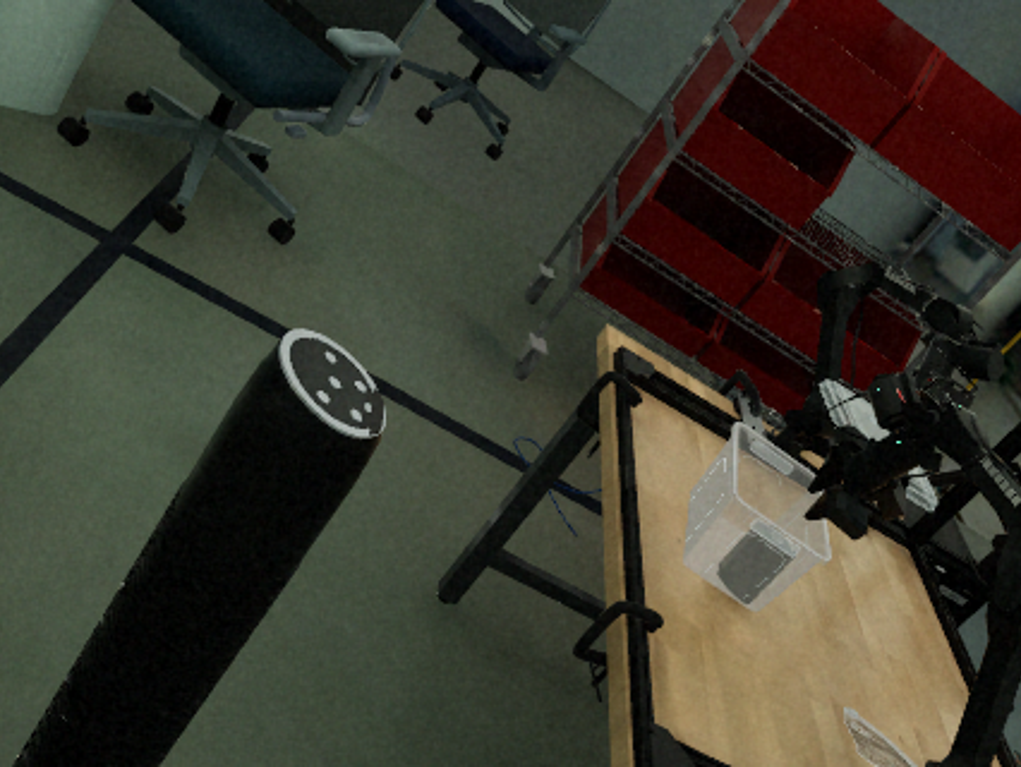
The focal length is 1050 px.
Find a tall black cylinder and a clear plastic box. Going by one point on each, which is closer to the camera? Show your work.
Tall black cylinder: at (128, 672), depth: about 111.5 cm
Clear plastic box: at (722, 545), depth: about 152.9 cm
Depths: 111.5 < 152.9
Answer: tall black cylinder
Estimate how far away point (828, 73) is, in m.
2.971
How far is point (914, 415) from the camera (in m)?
1.393
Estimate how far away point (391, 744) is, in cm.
196.7
